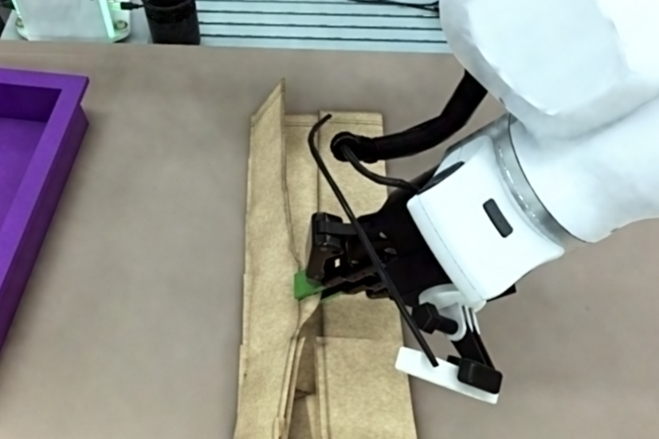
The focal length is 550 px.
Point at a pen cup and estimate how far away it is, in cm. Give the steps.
Pixel: (164, 3)
Opposite edges: (145, 13), (196, 7)
Size in pixels = √((196 - 145)² + (13 - 7)²) = 51 px
Actual size ≈ 8.1 cm
Distance from the camera = focal length × actual size / size in pixels = 550 × 8.1 / 51 = 87.4 cm
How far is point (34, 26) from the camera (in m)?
0.847
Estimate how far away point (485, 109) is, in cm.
65.8
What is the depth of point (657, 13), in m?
0.226
